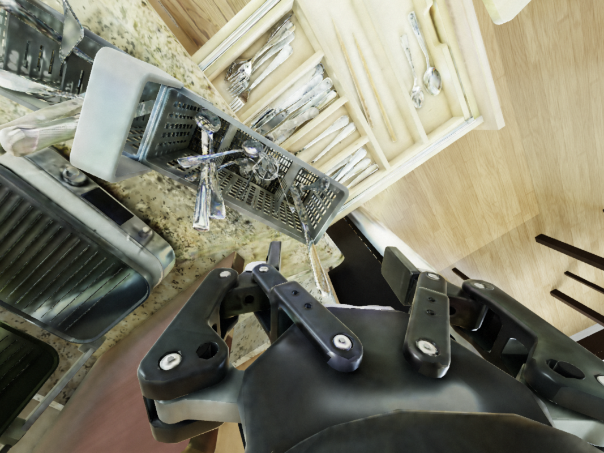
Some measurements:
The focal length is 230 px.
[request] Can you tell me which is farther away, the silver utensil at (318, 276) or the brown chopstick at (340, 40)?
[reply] the brown chopstick
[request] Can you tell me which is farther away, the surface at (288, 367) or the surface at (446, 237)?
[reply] the surface at (446, 237)
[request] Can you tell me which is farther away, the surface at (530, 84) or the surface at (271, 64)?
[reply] the surface at (530, 84)
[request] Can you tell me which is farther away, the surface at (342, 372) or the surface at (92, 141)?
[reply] the surface at (92, 141)
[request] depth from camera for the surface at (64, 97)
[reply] 25.5 centimetres
